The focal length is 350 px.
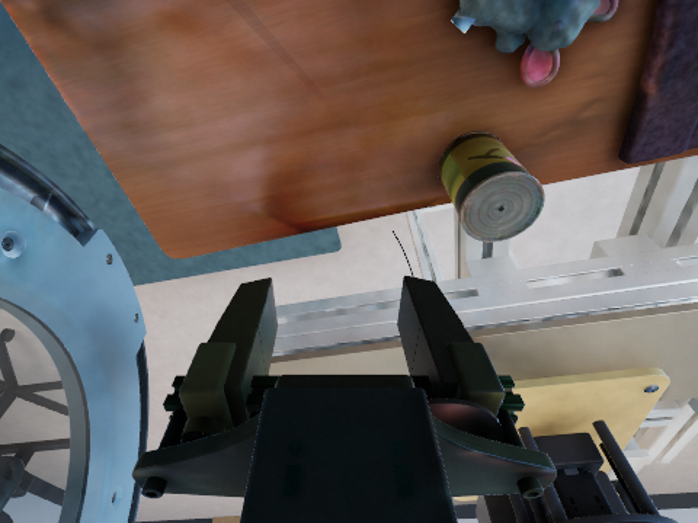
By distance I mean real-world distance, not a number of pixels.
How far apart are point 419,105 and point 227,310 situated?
6.57 inches

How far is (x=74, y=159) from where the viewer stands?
3.193 ft

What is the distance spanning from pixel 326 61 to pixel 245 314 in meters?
0.153

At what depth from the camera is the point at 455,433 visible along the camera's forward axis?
0.077 meters

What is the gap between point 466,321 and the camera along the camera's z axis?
0.870 feet

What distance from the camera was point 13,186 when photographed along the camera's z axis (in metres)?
0.111

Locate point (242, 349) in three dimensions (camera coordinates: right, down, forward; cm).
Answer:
(-3.1, 2.5, 9.9)

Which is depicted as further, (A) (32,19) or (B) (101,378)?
(A) (32,19)

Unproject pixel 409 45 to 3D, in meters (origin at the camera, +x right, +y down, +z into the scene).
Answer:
(0.032, -0.116, 0.190)

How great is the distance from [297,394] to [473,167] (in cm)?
17.0

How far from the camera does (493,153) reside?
0.196m

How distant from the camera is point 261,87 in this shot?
0.659 feet

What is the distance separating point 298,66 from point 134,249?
122.8 centimetres

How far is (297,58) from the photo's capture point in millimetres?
192

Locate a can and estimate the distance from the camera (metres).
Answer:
(480,176), 0.185 metres

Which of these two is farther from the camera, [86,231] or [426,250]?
[426,250]

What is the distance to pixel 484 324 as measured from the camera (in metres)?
0.261

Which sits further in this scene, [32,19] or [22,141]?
[22,141]
